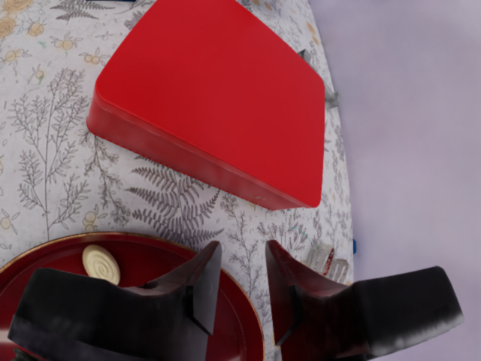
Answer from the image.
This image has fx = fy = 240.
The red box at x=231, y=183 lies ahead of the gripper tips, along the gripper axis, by 3.6 inches.
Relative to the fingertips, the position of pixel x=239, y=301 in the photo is lower.
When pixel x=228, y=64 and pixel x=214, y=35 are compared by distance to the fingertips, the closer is pixel x=228, y=64.
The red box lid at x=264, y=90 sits 6.1 inches from the gripper's fingertips.
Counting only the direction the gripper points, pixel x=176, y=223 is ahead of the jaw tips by 2.2 inches.
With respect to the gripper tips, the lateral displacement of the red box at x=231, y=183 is 0.4 inches to the left.
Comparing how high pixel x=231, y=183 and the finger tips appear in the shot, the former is higher.
